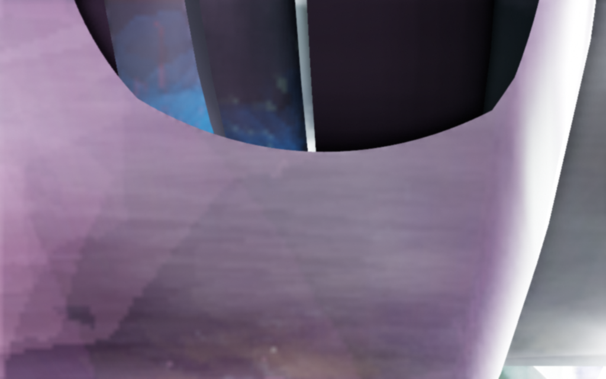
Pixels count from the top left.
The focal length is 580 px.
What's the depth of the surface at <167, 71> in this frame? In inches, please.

About 2.5 in.

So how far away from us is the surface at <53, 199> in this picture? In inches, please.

Estimated at 0.8 in.

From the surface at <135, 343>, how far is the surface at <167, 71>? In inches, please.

I get 1.7 in.

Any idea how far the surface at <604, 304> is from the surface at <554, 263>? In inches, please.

About 0.2 in.

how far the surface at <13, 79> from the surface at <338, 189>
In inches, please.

Around 0.4 in, point to point.

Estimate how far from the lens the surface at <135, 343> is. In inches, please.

It's 0.9 in away.

